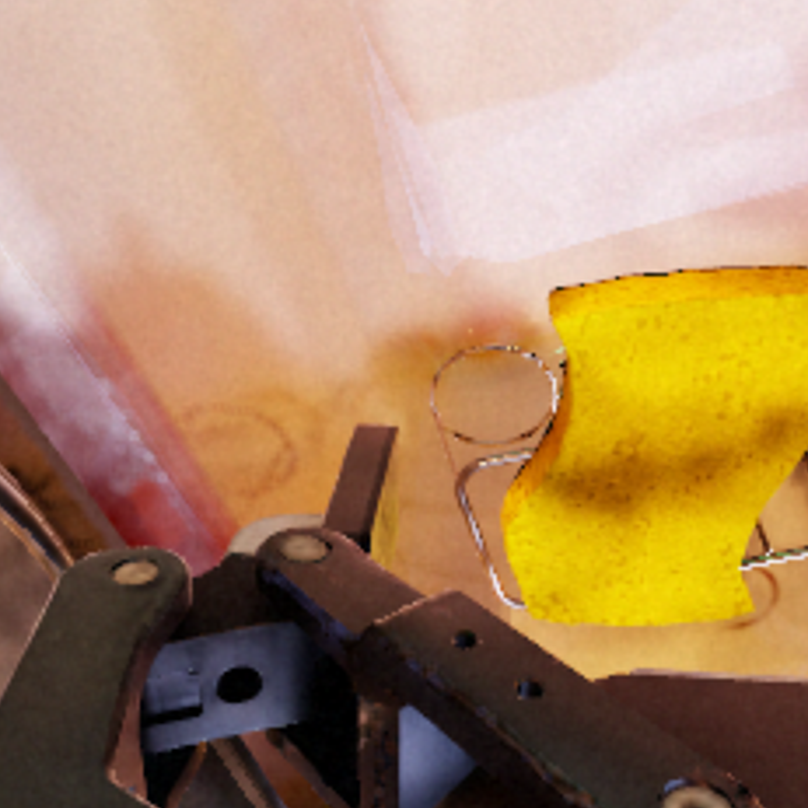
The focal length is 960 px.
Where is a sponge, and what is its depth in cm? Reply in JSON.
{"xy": [652, 372], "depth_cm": 23.7}
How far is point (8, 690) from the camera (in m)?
0.09
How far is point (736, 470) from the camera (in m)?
0.26
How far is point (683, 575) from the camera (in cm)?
28.4
